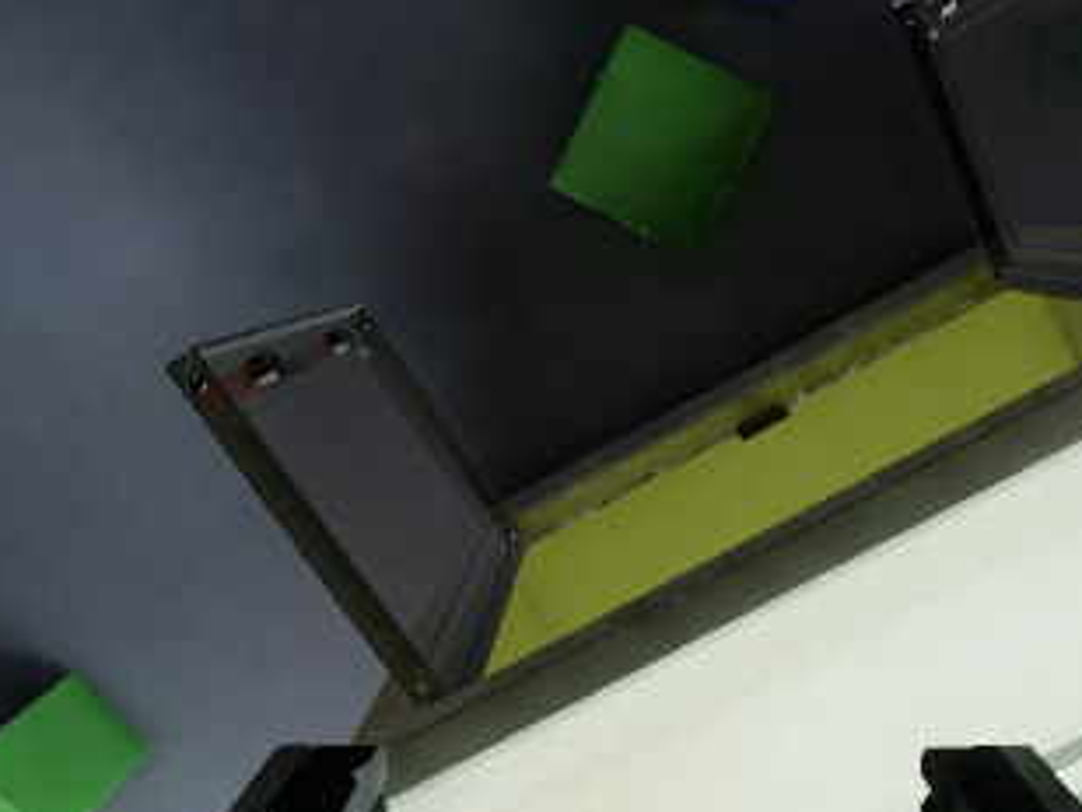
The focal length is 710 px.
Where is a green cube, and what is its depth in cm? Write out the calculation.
Position in the image: (653, 120)
Endpoints: (620, 223), (701, 59)
Size in the image = sqrt((701 - 620)^2 + (223 - 59)^2) = 183 px
True size ≈ 5.9 cm
Distance = focal length * true size / size in the image = 710 * 5.9 / 183 = 22.9 cm
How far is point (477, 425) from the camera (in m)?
0.309
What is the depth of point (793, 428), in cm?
30.2
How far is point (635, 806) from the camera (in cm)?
15.3
